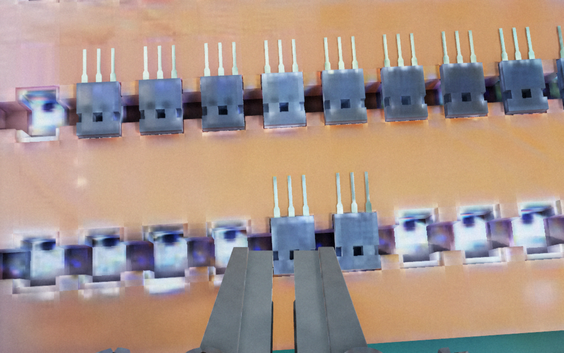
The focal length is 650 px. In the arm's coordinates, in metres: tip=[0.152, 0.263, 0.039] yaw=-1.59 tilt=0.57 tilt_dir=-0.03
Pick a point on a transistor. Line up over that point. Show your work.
Transistor: pixel (97, 108)
Spot straight below the gripper: (282, 290)
Offset right in the image ≈ -0.070 m
Offset up in the image ≈ 0.068 m
Image right, in the arm's axes = (cos(yaw), sin(yaw)) = (cos(-1.59), sin(-1.59)) = (-0.019, -1.000)
Image up, in the arm's axes = (-sin(yaw), cos(yaw)) = (1.000, -0.019)
Move = offset right * image right + offset up * image up = -0.070 * (-0.019, -1.000) + 0.068 * (1.000, -0.019) = (0.069, 0.069) m
New position = tip + move = (0.152, 0.263) + (0.069, 0.069) = (0.221, 0.332) m
Distance to move = sqrt(0.069^2 + 0.069^2) = 0.098 m
Lined up already (within 0.02 m)? 0.098 >= 0.02, so no
